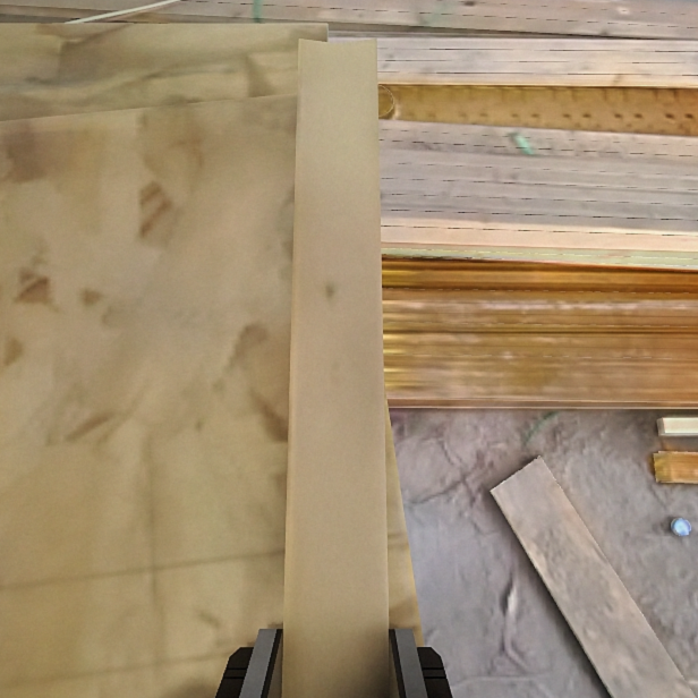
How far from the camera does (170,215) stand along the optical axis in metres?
0.27

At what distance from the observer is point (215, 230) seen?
10.64 inches

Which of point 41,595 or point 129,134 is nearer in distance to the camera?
point 41,595

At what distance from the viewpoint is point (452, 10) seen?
1.30m

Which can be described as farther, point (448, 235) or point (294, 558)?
point (448, 235)

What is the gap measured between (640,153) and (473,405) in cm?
59.1

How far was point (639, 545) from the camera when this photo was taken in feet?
3.36

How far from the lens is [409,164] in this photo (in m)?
1.07

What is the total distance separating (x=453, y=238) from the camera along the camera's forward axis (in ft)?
3.40

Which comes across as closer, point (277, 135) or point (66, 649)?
point (66, 649)

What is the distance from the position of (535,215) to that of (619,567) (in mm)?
577

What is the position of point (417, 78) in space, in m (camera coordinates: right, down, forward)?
(0.131, -0.517, 1.224)

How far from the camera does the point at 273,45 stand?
1.018 feet

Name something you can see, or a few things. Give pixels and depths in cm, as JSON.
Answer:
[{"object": "wooden plank", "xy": [578, 561], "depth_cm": 100.4}, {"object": "pale wooden strip", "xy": [341, 632], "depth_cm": 18.4}]

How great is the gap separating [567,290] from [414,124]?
1.361ft

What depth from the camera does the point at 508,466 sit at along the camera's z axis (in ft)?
3.47

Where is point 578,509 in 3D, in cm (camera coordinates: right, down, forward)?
(37.2, 26.0, 103.9)

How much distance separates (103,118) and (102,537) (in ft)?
0.60
